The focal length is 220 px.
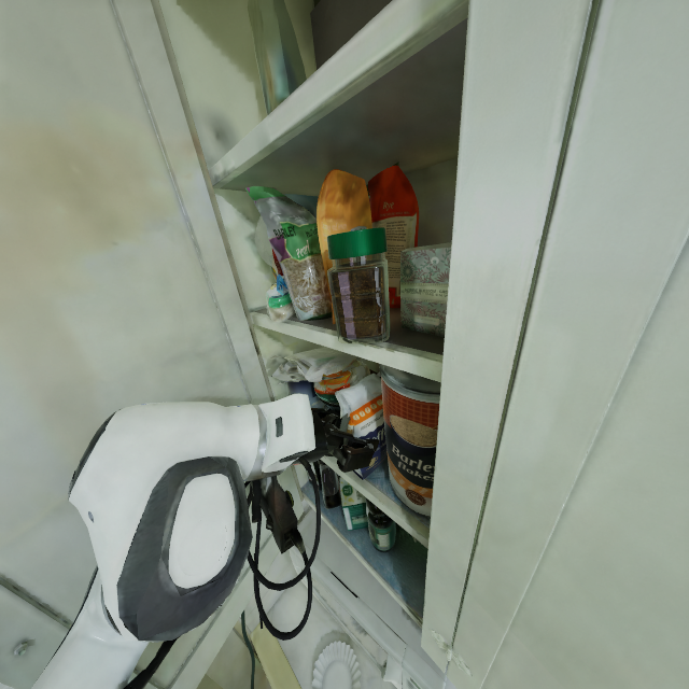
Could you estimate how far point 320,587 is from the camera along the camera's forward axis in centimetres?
64.2

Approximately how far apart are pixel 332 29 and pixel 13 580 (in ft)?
3.107

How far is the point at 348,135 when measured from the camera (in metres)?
0.257

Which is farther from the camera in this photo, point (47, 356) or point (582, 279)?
point (47, 356)

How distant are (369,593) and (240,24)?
1204 mm

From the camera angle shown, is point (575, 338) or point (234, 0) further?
point (234, 0)

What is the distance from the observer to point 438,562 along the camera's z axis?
0.286 meters

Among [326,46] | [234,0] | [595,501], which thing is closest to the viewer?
[595,501]

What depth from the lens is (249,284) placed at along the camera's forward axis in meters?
0.474

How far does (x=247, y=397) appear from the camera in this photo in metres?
0.466

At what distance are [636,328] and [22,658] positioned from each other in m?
0.597

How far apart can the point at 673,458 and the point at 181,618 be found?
30.4 cm

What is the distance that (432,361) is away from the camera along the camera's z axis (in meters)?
0.214

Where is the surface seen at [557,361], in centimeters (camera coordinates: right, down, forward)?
(12.2, 1.0, 12.9)

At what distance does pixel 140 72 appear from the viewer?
0.898ft

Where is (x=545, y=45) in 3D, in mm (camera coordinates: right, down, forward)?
(84, -125, 94)

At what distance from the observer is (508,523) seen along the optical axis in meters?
0.192
